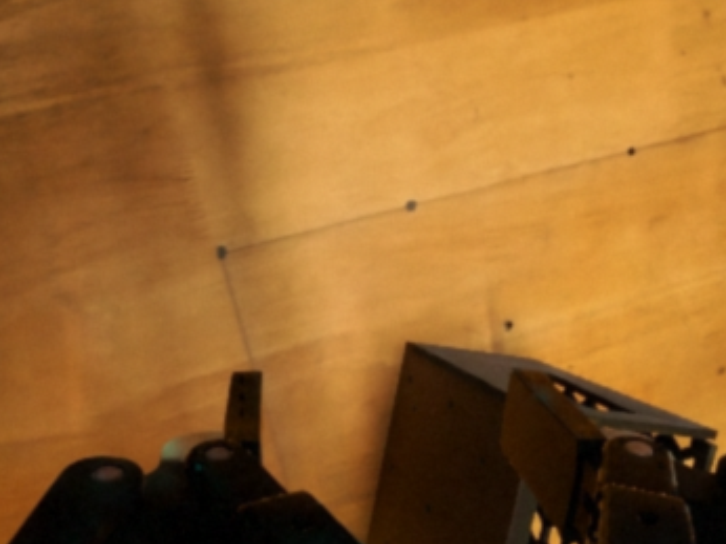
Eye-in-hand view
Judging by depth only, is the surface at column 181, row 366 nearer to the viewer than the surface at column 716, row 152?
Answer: Yes.
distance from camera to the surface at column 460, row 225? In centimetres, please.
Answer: Approximately 38.1 centimeters.
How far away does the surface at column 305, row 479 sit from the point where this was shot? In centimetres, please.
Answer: Maybe 36.8 centimeters.
